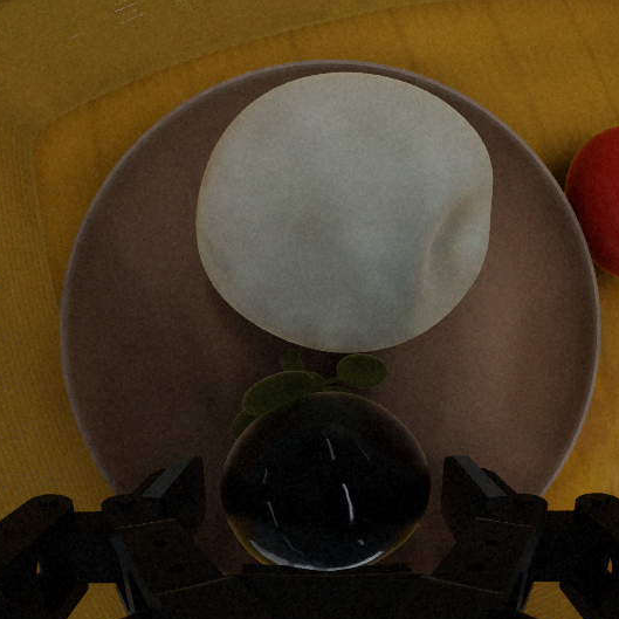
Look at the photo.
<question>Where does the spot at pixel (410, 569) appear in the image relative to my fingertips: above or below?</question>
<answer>below</answer>
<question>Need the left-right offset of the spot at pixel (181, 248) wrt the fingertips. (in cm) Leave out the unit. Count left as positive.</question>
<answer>5.4</answer>
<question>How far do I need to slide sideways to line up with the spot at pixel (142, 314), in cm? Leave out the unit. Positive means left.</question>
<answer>7.0</answer>
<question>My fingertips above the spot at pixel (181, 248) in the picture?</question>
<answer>no</answer>
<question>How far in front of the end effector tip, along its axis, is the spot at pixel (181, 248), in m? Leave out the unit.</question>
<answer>0.028</answer>
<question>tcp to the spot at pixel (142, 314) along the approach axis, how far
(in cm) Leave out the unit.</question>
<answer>2.7</answer>
